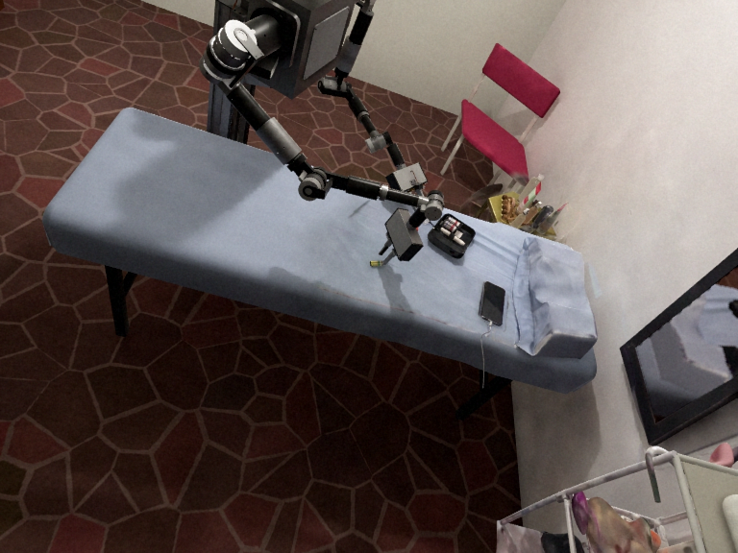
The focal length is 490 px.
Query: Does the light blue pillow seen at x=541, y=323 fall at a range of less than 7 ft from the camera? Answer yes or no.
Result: yes
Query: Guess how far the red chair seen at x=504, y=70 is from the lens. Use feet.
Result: ~9.7 ft
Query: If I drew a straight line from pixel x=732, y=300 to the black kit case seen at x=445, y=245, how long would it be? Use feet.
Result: ~2.8 ft
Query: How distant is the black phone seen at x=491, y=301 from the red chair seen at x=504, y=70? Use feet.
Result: ~6.1 ft
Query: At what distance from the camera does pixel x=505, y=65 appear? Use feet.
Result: ~9.6 ft
